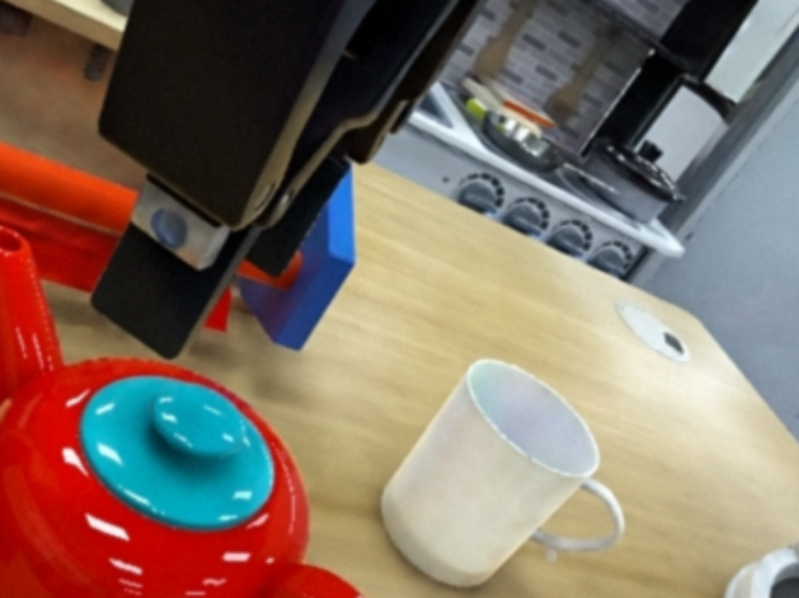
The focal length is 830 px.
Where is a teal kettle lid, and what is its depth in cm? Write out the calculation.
Position in the image: (203, 477)
Endpoints: (86, 406), (268, 497)
Span in the image = √((268 - 86)² + (497 - 406)²) = 203 px
True span ≈ 5.5 cm
Distance = focal length × true span / span in the image = 830 × 5.5 / 203 = 22.5 cm
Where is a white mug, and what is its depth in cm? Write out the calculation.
Position in the image: (436, 511)
Endpoints: (453, 584), (573, 412)
Span in the image = √((573 - 453)² + (584 - 412)²) = 210 px
True span ≈ 9.9 cm
Distance = focal length × true span / span in the image = 830 × 9.9 / 210 = 39.1 cm
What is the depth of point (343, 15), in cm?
11.0
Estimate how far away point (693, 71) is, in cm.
115.0
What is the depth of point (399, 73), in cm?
14.8
